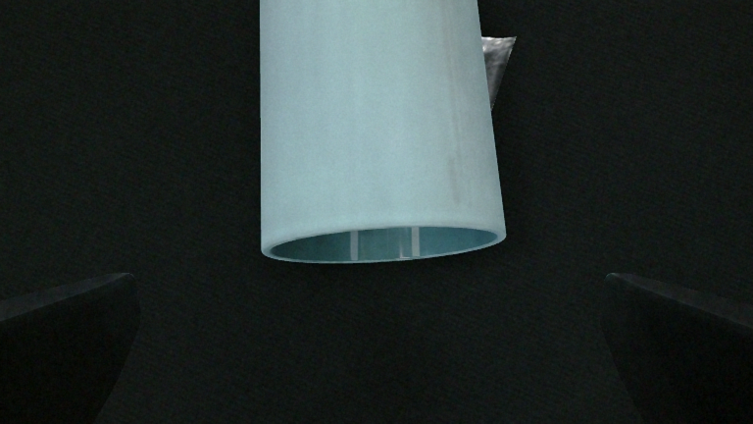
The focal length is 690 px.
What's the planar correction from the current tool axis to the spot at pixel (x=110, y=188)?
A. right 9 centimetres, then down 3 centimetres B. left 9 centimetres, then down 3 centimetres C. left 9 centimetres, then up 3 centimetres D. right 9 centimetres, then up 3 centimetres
B

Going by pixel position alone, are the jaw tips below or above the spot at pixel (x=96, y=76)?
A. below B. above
A

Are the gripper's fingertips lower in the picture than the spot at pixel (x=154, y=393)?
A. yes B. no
B

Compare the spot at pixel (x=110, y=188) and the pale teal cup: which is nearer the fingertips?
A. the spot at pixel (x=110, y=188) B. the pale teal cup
B

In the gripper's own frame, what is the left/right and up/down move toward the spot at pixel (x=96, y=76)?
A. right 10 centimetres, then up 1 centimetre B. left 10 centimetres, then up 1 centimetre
B

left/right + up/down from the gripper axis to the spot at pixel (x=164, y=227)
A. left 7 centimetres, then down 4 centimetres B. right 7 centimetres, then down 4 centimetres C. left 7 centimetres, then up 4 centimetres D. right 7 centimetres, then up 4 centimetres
A

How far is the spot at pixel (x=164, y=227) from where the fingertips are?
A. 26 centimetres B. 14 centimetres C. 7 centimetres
B

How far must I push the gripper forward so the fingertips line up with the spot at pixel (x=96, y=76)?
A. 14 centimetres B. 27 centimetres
A

